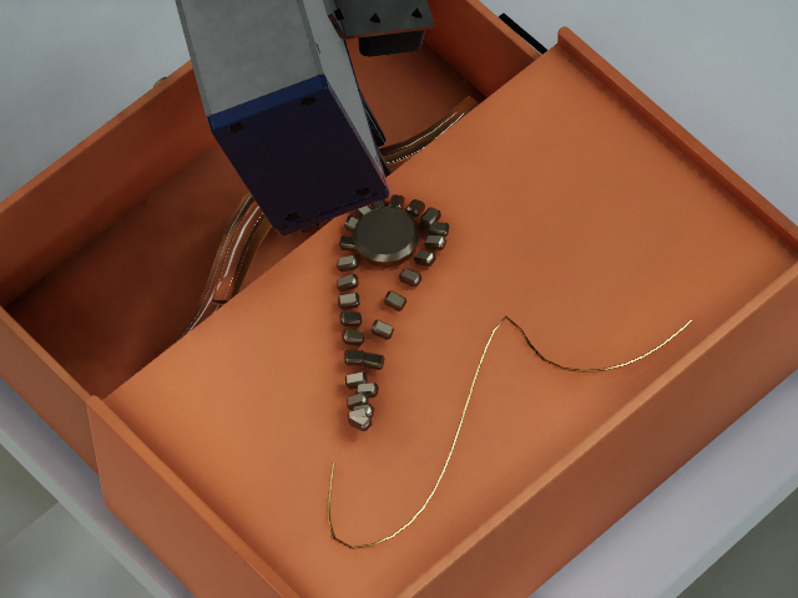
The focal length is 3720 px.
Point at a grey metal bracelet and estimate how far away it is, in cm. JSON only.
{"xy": [394, 231], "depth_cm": 140.4}
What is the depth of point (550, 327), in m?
1.390
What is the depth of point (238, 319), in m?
1.396
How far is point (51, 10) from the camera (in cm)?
156.4
